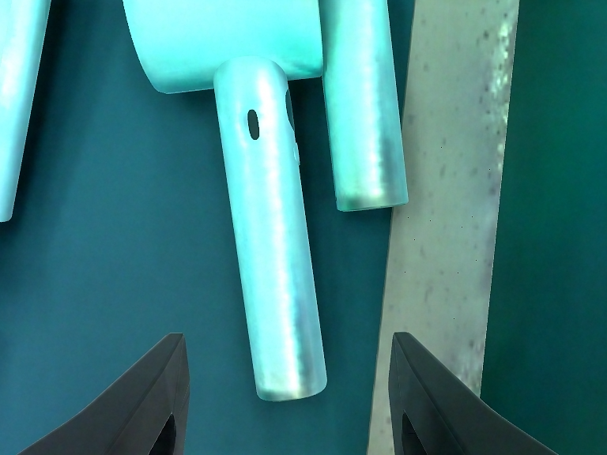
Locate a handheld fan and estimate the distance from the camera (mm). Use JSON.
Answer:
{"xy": [177, 53], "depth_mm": 173}

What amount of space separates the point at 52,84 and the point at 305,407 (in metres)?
0.143

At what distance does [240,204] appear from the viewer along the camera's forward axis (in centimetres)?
18.0

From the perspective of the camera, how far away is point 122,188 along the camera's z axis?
215 millimetres

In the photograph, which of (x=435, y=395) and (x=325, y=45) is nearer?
(x=435, y=395)

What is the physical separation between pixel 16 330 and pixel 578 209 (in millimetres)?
201

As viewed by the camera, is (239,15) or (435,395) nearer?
(435,395)

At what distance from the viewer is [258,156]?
17.8 centimetres

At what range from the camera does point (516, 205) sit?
0.216m

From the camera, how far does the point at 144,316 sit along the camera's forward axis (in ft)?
0.701

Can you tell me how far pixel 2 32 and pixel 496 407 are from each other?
197 millimetres

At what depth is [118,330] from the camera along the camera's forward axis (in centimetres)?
21.3

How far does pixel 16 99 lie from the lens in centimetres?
18.3

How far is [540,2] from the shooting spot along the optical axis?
21.8 cm

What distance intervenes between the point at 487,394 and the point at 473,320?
27 mm

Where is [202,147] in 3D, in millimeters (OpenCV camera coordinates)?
(-35, -28, 216)

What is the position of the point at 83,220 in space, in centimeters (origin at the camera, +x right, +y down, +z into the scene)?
(-7.7, -0.2, 21.4)

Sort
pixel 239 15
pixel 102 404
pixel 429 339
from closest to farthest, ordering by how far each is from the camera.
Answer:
pixel 102 404 < pixel 239 15 < pixel 429 339
